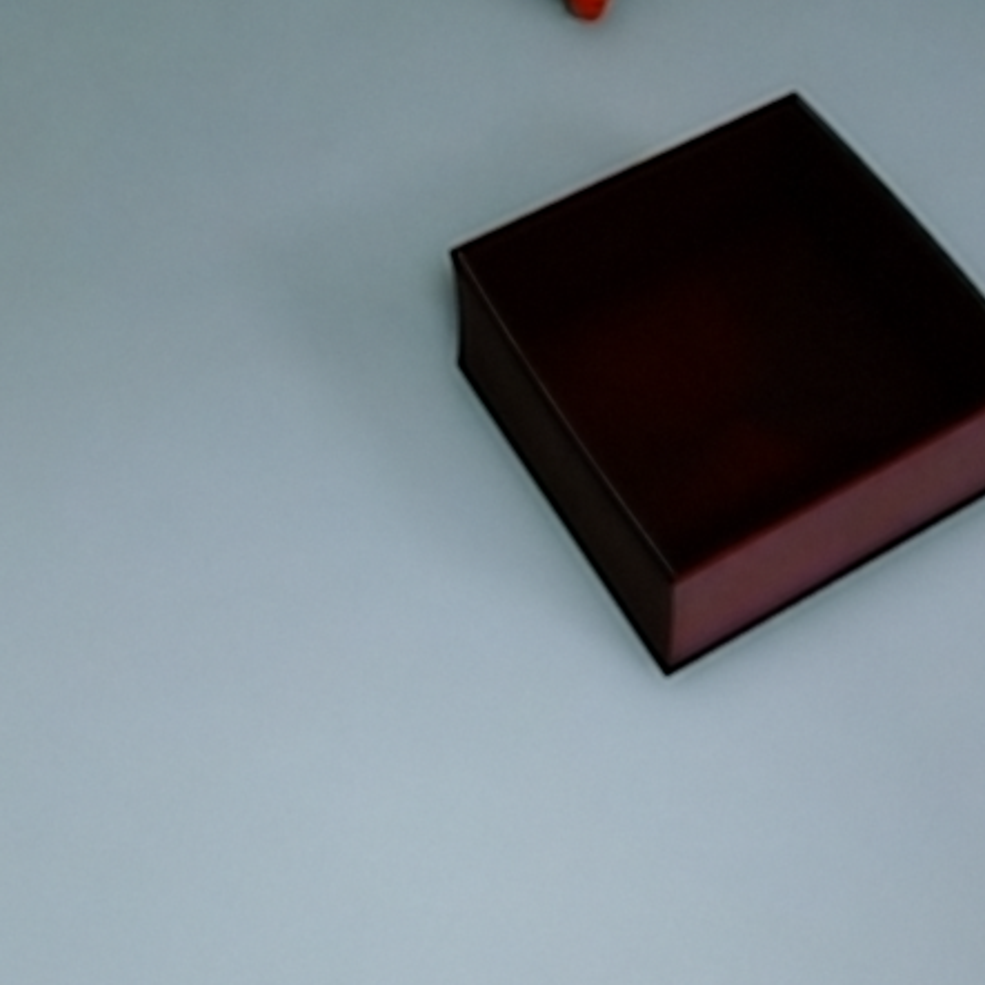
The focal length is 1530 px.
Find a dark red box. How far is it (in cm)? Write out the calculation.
Position in the image: (705, 401)
Edge pixels: (531, 479), (942, 245)
Size in pixels = sqrt((942 - 531)^2 + (479 - 245)^2) = 473 px
Actual size ≈ 12.9 cm
Depth = focal length * actual size / size in pixels = 1530 * 12.9 / 473 = 41.7 cm
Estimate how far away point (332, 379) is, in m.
0.456
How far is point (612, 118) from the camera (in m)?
0.501
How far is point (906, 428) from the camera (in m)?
0.445
